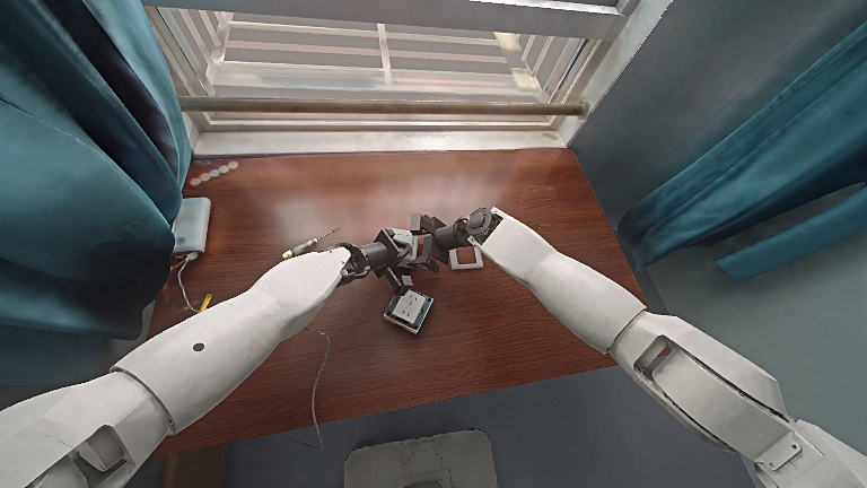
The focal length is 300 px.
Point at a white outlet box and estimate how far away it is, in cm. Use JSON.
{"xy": [411, 313], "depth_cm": 68.9}
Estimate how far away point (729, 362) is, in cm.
36.0
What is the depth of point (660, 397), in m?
0.389
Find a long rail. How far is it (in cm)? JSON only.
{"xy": [541, 109], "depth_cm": 91.0}
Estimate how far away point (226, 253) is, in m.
0.732
